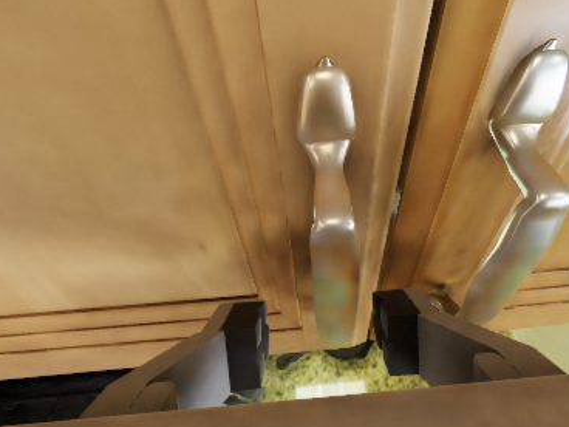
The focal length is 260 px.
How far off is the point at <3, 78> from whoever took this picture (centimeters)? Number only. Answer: 7.0
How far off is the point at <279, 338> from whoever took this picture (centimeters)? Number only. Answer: 14.5
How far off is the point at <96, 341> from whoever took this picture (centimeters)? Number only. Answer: 15.0
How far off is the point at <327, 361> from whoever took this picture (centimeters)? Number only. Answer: 61.9
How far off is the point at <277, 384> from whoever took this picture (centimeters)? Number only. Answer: 60.5
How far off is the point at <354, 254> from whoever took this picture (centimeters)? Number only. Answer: 6.2
